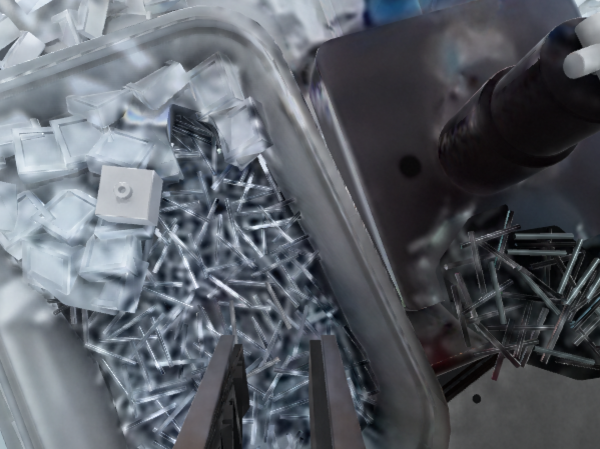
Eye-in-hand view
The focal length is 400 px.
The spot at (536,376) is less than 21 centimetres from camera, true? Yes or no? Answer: No
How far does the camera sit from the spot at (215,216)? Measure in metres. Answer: 0.176 metres
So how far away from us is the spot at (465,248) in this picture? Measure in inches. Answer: 5.7 inches
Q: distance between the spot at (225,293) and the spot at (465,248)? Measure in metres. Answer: 0.097 metres
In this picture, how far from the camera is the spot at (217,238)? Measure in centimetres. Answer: 17.0 centimetres
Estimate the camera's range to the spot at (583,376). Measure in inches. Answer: 5.6 inches
